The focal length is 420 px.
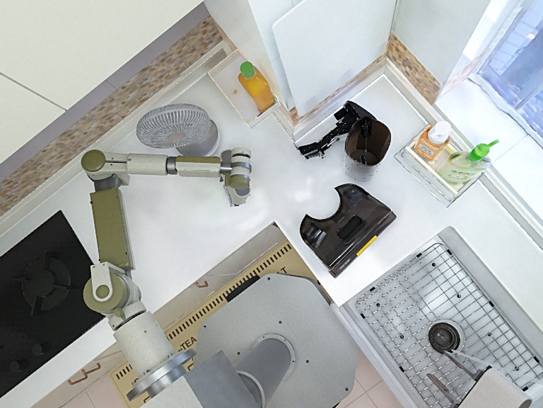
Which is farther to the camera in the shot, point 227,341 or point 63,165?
point 227,341

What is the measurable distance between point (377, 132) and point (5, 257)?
136.5 centimetres

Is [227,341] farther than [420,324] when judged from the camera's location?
Yes

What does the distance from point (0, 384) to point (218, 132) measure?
45.46 inches

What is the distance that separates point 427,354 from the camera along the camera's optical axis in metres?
1.48

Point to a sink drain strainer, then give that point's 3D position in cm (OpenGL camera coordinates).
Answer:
(445, 336), at (62.0, -47.3, -150.8)

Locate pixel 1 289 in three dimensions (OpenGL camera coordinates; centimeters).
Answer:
(-96.7, -30.5, -151.4)

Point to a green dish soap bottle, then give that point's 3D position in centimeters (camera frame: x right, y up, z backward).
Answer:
[453,165], at (46.9, 9.9, -108.9)

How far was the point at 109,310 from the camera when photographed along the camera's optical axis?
35.46 inches

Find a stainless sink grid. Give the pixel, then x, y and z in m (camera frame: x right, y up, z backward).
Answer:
[417,256], at (0.519, -0.187, -1.501)

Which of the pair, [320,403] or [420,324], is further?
[320,403]

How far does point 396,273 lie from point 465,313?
0.26m

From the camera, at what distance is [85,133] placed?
1.41 m

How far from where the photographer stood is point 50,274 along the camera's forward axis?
146.7cm

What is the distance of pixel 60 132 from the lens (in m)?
1.33

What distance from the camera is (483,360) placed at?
1447 millimetres

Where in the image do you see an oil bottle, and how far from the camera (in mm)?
[252, 85], 1093 mm

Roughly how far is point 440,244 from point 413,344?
36.0 centimetres

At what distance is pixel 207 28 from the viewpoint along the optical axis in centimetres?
135.1

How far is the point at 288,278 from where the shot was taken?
1.77 metres

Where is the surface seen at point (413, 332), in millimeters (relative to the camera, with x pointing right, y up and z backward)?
(503, -455, -1498)
